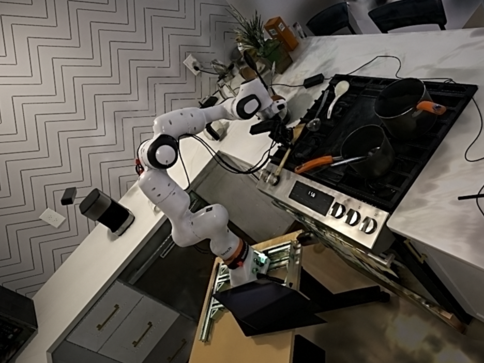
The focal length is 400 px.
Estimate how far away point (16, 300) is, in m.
2.320
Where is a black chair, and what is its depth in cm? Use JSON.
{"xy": [405, 10], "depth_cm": 209.5}
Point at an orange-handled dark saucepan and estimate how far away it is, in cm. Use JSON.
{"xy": [384, 157], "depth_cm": 135.9}
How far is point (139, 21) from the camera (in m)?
2.490
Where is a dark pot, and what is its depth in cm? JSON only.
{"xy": [418, 112], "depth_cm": 133.9}
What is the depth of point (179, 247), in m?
2.332
